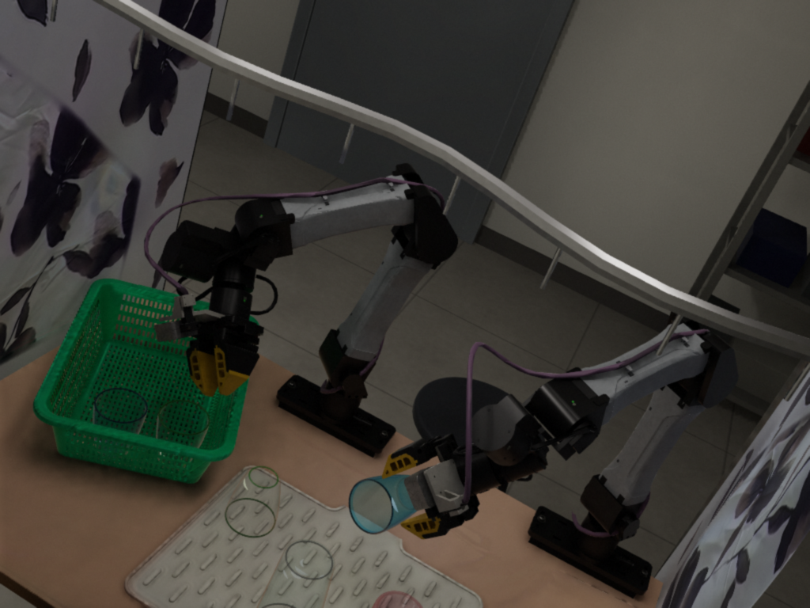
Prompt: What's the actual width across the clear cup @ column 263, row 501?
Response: Around 0.2 feet, I'd say.

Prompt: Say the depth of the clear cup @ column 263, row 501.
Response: Looks like 4.3 feet.

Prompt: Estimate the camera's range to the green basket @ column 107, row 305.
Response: Estimated at 5.2 feet.

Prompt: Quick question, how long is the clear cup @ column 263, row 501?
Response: Maybe 0.3 feet.

